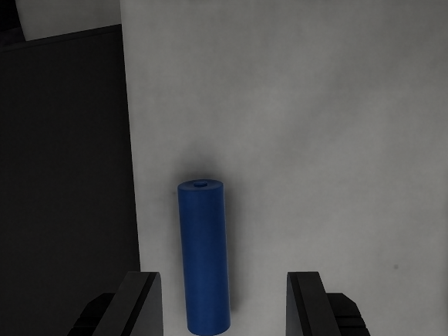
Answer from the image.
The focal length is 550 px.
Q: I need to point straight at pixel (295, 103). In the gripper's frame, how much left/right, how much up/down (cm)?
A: Right by 2.1cm / up by 4.1cm
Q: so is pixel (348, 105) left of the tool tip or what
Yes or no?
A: No
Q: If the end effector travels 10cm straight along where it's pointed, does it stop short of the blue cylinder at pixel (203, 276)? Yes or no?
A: No
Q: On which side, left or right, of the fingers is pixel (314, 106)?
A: Right
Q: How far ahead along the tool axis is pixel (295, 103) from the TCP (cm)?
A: Approx. 6.7cm
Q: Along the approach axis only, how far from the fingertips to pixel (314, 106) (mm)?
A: Approx. 67mm
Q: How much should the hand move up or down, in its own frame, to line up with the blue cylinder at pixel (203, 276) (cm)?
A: Down by 1.2cm
